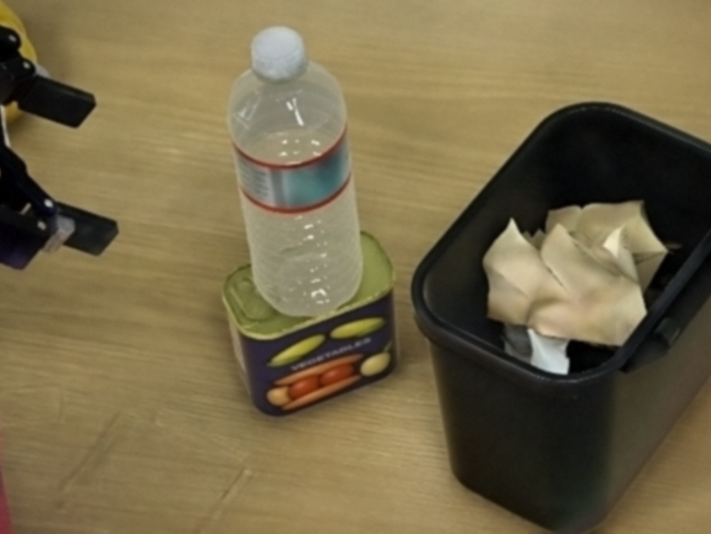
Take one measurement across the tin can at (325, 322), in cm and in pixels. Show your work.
Physical span ≈ 9.8 cm
Opposite edges: (234, 349), (394, 302)
Apparent span = sqrt((394 - 234)^2 + (349 - 302)^2) = 167 px
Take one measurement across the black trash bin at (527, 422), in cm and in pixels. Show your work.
Physical span ≈ 23.6 cm
Opposite edges: (452, 473), (699, 137)
Apparent span = sqrt((699 - 452)^2 + (473 - 137)^2) = 417 px
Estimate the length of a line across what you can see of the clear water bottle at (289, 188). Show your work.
Physical span ≈ 6.3 cm
Opposite edges: (239, 194), (353, 181)
Apparent span = sqrt((353 - 239)^2 + (194 - 181)^2) = 115 px
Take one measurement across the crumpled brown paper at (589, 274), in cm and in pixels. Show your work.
Physical span ≈ 9.8 cm
Opposite edges: (488, 280), (656, 271)
Apparent span = sqrt((656 - 488)^2 + (280 - 271)^2) = 168 px
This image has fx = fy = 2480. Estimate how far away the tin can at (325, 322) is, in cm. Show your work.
Depth = focal length * physical span / apparent span = 2480 * 9.8 / 167 = 145.5 cm
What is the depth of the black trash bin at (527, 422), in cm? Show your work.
Depth = focal length * physical span / apparent span = 2480 * 23.6 / 417 = 140.4 cm
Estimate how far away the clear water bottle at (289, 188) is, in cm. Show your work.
Depth = focal length * physical span / apparent span = 2480 * 6.3 / 115 = 135.9 cm
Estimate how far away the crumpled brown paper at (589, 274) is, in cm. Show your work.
Depth = focal length * physical span / apparent span = 2480 * 9.8 / 168 = 144.7 cm
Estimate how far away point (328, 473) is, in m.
1.453
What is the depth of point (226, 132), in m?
1.638
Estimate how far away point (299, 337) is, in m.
1.430
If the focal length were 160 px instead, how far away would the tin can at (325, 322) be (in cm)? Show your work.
Depth = focal length * physical span / apparent span = 160 * 9.8 / 167 = 9.4 cm
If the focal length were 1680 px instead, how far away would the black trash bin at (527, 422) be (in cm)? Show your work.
Depth = focal length * physical span / apparent span = 1680 * 23.6 / 417 = 95.1 cm
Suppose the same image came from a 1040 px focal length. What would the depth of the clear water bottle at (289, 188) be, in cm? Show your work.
Depth = focal length * physical span / apparent span = 1040 * 6.3 / 115 = 57.0 cm
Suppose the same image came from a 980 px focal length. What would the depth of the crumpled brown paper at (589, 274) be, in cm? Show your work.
Depth = focal length * physical span / apparent span = 980 * 9.8 / 168 = 57.2 cm
